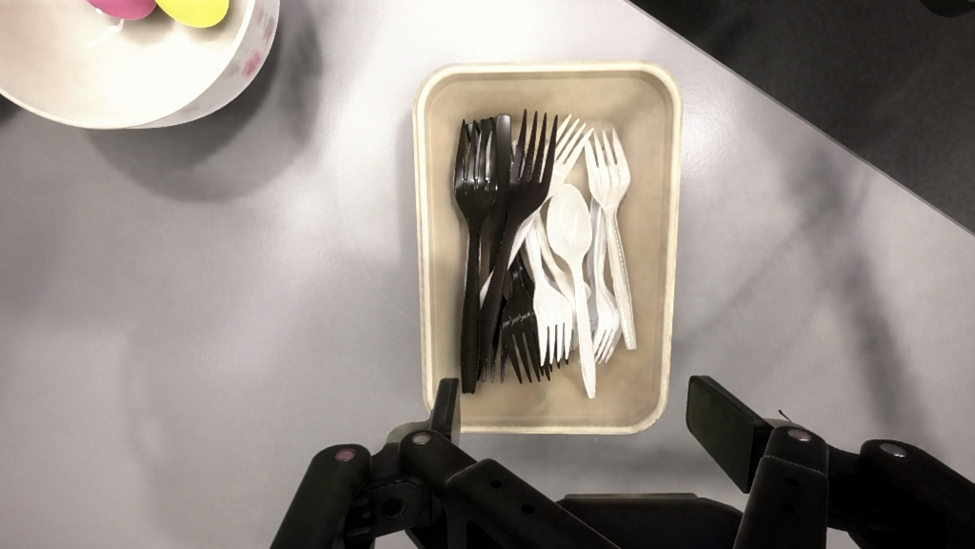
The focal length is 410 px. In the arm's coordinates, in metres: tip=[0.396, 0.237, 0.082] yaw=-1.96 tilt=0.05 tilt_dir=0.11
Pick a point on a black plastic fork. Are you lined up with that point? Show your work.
Black plastic fork: pixel (472, 196)
Where the gripper would land: (542, 324)
Error right in the picture ~ -0.043 m
Error up in the picture ~ 0.079 m
Picture right, in the arm's axes = (cos(yaw), sin(yaw)) = (cos(-1.96), sin(-1.96)) = (-0.379, -0.925)
Picture up, in the arm's axes = (-sin(yaw), cos(yaw)) = (0.925, -0.379)
Move = error right * picture right + error up * picture up = -0.043 * (-0.379, -0.925) + 0.079 * (0.925, -0.379) = (0.089, 0.010) m
Goal = tip + move = (0.396, 0.237) + (0.089, 0.010) = (0.485, 0.247) m
Distance to move = sqrt(0.089**2 + 0.010**2) = 0.090 m
Lined up (within 0.02 m)? 0.090 >= 0.02, so no
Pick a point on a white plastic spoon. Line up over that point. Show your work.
White plastic spoon: pixel (570, 212)
Where the gripper would land: (542, 324)
Error right in the picture ~ 0.022 m
Error up in the picture ~ 0.070 m
Picture right, in the arm's axes = (cos(yaw), sin(yaw)) = (cos(-1.96), sin(-1.96)) = (-0.379, -0.925)
Picture up, in the arm's axes = (-sin(yaw), cos(yaw)) = (0.925, -0.379)
Move = error right * picture right + error up * picture up = 0.022 * (-0.379, -0.925) + 0.070 * (0.925, -0.379) = (0.056, -0.047) m
Goal = tip + move = (0.396, 0.237) + (0.056, -0.047) = (0.452, 0.190) m
Distance to move = sqrt(0.056**2 + (-0.047)**2) = 0.073 m
Lined up to begin with (within 0.02 m)? 0.073 >= 0.02, so no
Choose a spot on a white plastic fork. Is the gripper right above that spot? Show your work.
White plastic fork: pixel (605, 186)
Where the gripper would land: (542, 324)
Error right in the picture ~ 0.040 m
Error up in the picture ~ 0.086 m
Picture right, in the arm's axes = (cos(yaw), sin(yaw)) = (cos(-1.96), sin(-1.96)) = (-0.379, -0.925)
Picture up, in the arm's axes = (-sin(yaw), cos(yaw)) = (0.925, -0.379)
Move = error right * picture right + error up * picture up = 0.040 * (-0.379, -0.925) + 0.086 * (0.925, -0.379) = (0.064, -0.070) m
Goal = tip + move = (0.396, 0.237) + (0.064, -0.070) = (0.460, 0.167) m
Distance to move = sqrt(0.064**2 + (-0.070)**2) = 0.095 m
Lined up (within 0.02 m)? 0.095 >= 0.02, so no
